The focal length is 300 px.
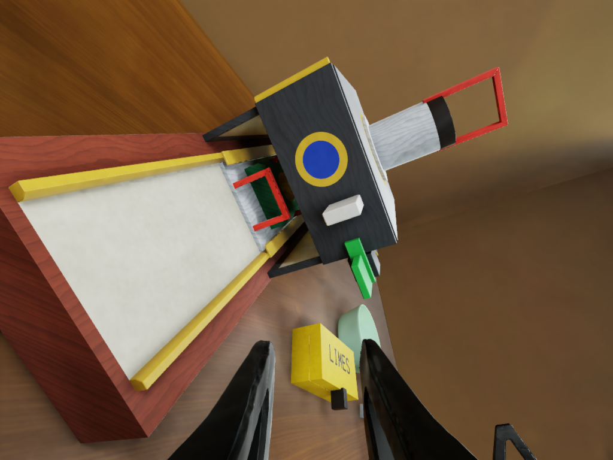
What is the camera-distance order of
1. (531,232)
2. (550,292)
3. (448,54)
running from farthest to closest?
(531,232) → (550,292) → (448,54)

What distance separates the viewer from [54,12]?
0.707 ft

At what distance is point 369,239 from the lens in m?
0.232

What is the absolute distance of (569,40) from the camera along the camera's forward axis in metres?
0.494

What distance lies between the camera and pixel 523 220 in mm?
879

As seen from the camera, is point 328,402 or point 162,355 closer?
point 162,355

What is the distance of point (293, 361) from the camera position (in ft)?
1.172

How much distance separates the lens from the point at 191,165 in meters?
0.213

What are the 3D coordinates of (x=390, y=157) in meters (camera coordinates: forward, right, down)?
(0.285, 0.080, -0.069)

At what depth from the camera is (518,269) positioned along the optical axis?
83.4cm

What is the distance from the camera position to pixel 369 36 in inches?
17.80

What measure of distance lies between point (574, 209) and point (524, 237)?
0.148 metres

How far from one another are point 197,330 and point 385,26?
1.591ft

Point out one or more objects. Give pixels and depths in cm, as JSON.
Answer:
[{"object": "yellow box", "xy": [323, 354], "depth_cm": 35.0}, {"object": "white cylinder", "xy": [388, 144], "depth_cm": 27.9}]

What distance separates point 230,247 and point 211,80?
274 mm

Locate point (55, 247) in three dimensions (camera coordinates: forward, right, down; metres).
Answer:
(0.124, -0.104, 0.007)

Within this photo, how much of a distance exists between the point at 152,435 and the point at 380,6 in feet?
1.763

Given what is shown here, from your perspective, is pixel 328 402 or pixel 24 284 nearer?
pixel 24 284
